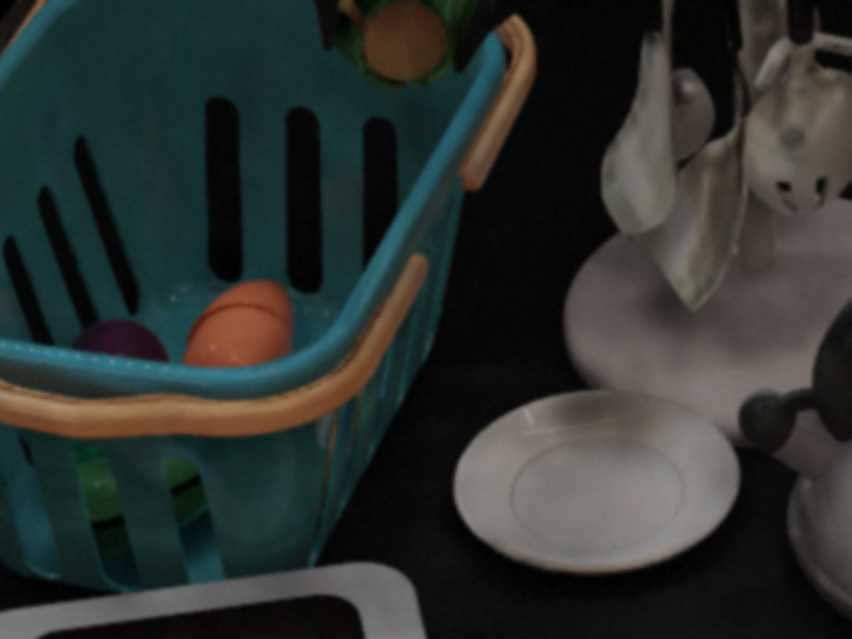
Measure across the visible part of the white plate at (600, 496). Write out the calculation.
True size ≈ 10.0 cm
Edges: (453, 483), (740, 483)
Size in the image = 740 − 453 = 287 px
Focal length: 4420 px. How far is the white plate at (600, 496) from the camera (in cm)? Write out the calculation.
Distance = focal length × true size ÷ size in the image = 4420 × 10.0 ÷ 287 = 154.0 cm
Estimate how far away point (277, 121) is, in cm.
162.0
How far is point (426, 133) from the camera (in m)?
1.600
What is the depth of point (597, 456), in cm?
156.7
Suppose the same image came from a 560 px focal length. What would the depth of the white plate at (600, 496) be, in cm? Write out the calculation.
Distance = focal length × true size ÷ size in the image = 560 × 10.0 ÷ 287 = 19.5 cm
